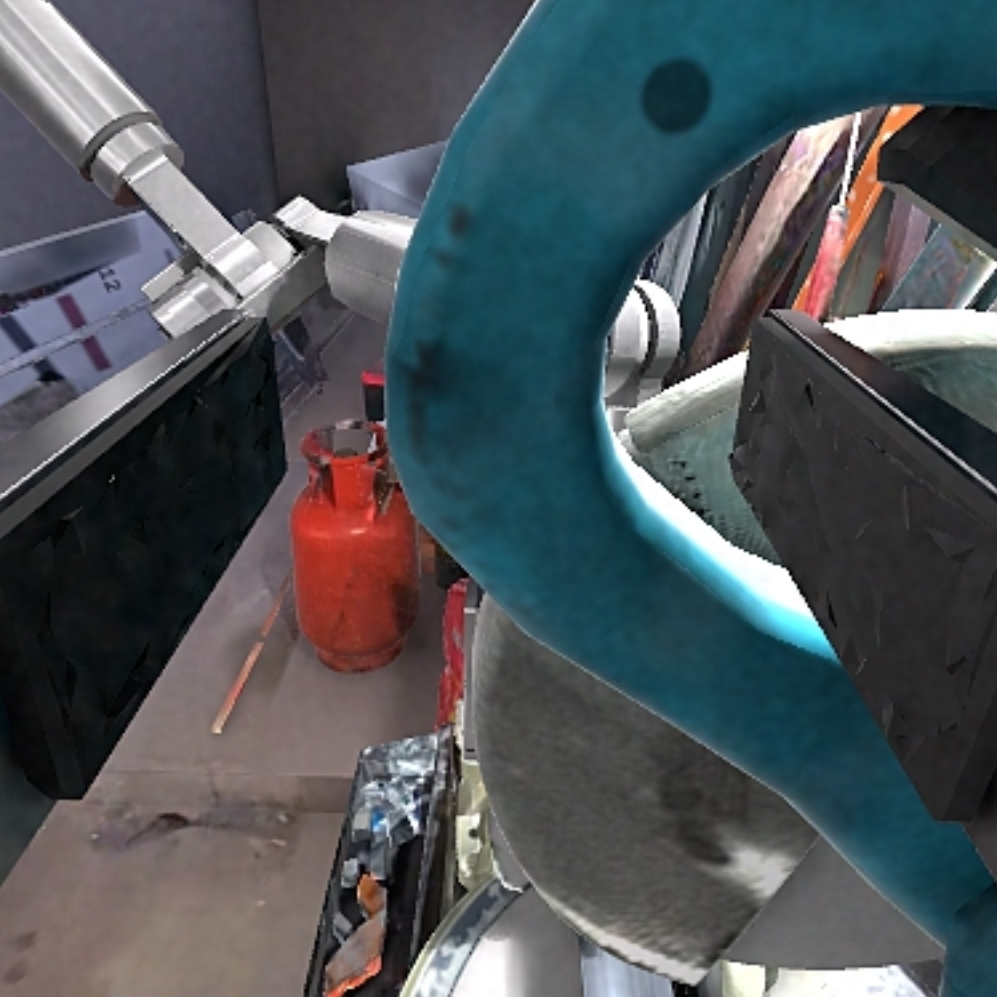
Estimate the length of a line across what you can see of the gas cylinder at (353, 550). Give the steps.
Real span ≈ 59.8 cm
Edge pixels: (343, 421), (364, 671)
Span in pixels = √((364 − 343)² + (671 − 421)²) = 251 px
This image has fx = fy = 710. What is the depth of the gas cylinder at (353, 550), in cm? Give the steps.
Distance = focal length × real span / span in pixels = 710 × 59.8 / 251 = 169.2 cm
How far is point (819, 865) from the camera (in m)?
0.25
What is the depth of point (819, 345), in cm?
7.4
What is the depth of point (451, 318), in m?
0.10
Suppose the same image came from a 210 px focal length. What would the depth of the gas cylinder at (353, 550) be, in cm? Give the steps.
Distance = focal length × real span / span in pixels = 210 × 59.8 / 251 = 50.0 cm
